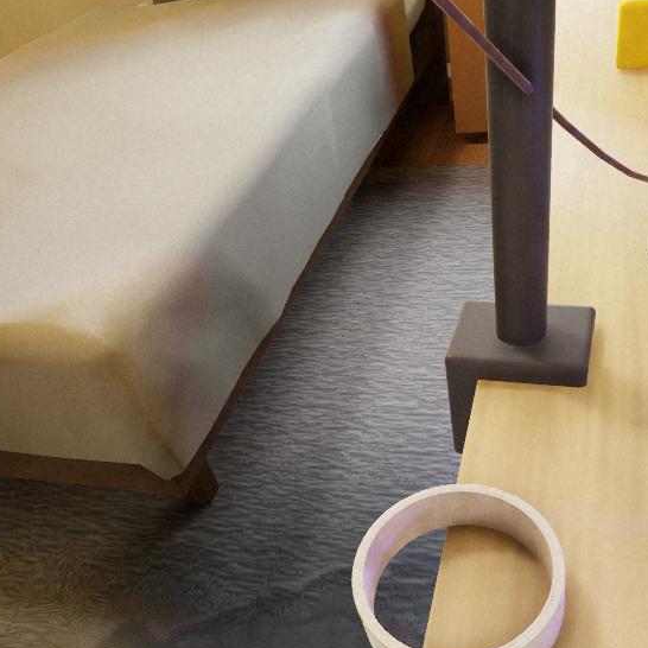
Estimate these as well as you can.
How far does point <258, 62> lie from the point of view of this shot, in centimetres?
Roughly 172 centimetres.
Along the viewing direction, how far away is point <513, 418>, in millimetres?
I'd say 341 millimetres.
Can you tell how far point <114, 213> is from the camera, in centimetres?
Depth: 120 centimetres.
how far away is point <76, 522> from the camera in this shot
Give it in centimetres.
I'd estimate 139 centimetres.
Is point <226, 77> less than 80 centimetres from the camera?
nope
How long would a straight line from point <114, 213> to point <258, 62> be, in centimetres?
It comes to 70 centimetres.
